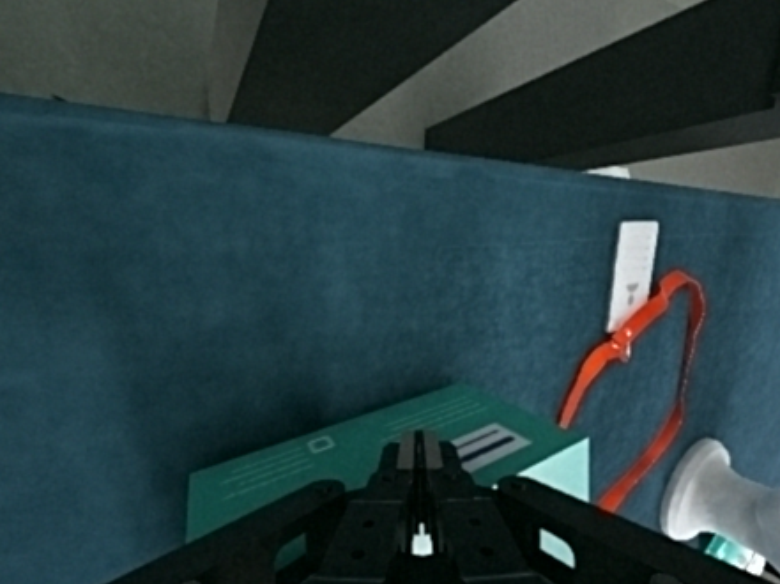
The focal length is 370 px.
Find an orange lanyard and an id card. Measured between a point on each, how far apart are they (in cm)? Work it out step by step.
Orange lanyard: pixel (630, 331), depth ≈ 32.7 cm
Id card: pixel (632, 243), depth ≈ 31.8 cm
Difference in the image plane ≈ 7.5 cm
Depth difference = 32.7 - 31.8 = 0.9 cm
Straight-line distance = √(difference in the image plane² + depth difference²) = √(7.5² + 0.9²) = 7.6 cm
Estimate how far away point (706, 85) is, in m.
0.45
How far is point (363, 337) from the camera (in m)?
0.22
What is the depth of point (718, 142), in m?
0.53
